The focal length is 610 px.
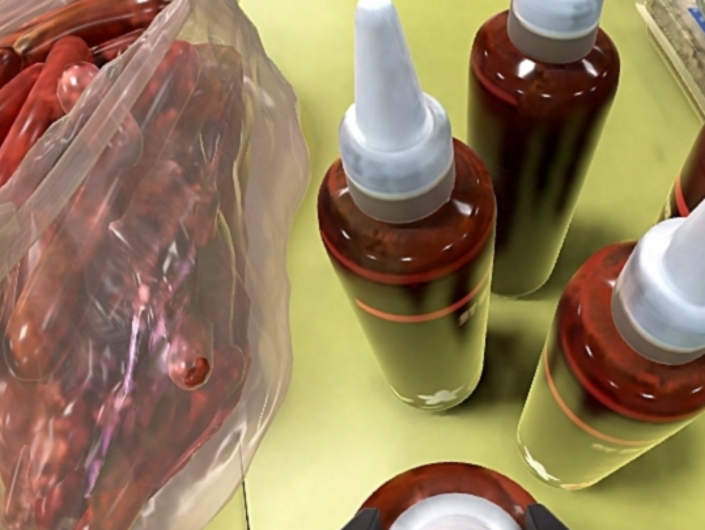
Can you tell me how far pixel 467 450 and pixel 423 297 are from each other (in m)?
0.138

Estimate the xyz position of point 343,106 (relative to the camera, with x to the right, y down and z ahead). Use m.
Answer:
(-0.008, -0.101, 0.385)

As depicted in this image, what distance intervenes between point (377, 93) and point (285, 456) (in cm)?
21.2

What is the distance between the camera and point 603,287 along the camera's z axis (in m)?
0.138

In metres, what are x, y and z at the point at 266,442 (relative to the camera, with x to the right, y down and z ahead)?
(-0.044, 0.086, 0.293)

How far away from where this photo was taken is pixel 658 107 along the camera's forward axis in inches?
13.68

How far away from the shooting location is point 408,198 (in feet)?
0.468

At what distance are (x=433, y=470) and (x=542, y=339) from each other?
18.3cm

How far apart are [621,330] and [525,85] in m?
0.084

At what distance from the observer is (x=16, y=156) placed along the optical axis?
0.241 meters

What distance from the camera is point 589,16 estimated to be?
15.5cm

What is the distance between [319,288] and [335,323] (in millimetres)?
23

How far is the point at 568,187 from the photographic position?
8.49 inches

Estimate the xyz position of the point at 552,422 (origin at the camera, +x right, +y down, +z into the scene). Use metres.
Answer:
(0.061, 0.048, 0.176)

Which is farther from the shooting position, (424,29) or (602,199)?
(424,29)

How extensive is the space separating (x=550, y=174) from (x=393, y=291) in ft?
0.266

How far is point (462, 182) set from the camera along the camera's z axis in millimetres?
158

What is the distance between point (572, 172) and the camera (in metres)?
0.206

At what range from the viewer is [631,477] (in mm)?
252
